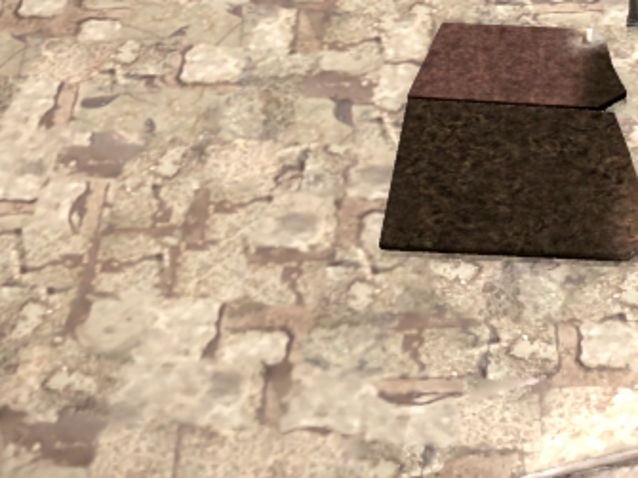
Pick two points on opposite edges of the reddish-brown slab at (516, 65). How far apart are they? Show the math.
True span ≈ 38.8 cm
Opposite edges: (423, 61), (615, 70)
Span in the image = √((615 - 423)² + (70 - 61)²) = 192 px
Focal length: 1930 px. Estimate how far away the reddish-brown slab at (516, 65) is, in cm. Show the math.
Depth = focal length · true span / span in the image = 1930 · 38.8 / 192 = 390.0 cm
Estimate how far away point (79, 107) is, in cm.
381.0
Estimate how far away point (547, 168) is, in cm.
362.2
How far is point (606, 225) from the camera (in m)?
3.492
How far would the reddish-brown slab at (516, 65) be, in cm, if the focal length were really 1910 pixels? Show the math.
Depth = focal length · true span / span in the image = 1910 · 38.8 / 192 = 386.0 cm
